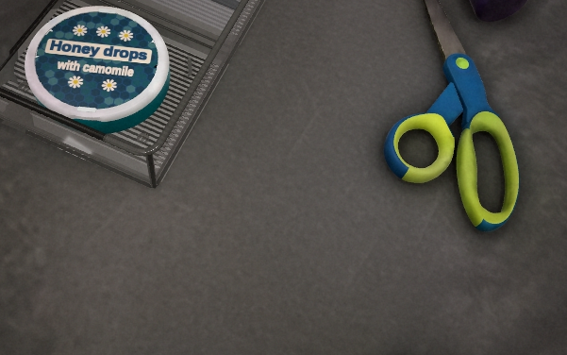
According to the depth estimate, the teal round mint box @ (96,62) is 30.6 cm from the camera.
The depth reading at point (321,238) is 30.7 cm.
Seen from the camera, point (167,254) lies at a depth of 29.1 cm.
